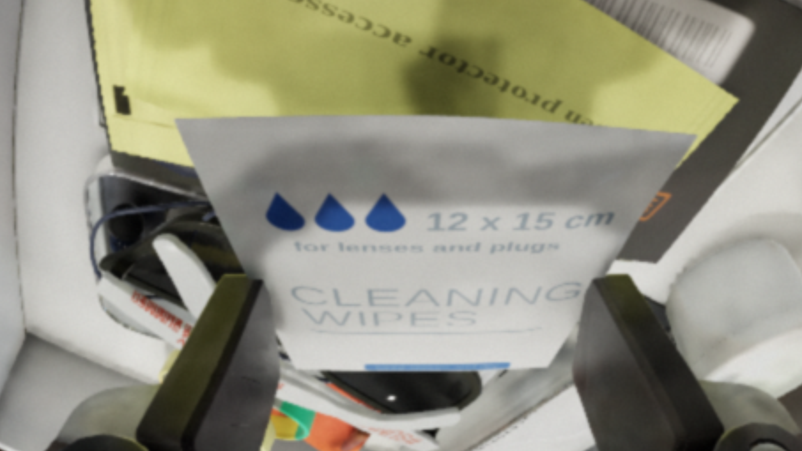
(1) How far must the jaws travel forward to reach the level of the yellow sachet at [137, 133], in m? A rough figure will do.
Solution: 0.04 meters
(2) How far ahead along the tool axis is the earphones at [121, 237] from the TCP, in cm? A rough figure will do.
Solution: 6 centimeters
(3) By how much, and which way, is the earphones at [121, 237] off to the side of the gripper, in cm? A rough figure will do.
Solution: 9 centimeters left
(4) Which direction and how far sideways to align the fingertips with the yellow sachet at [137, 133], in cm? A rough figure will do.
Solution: 7 centimeters left
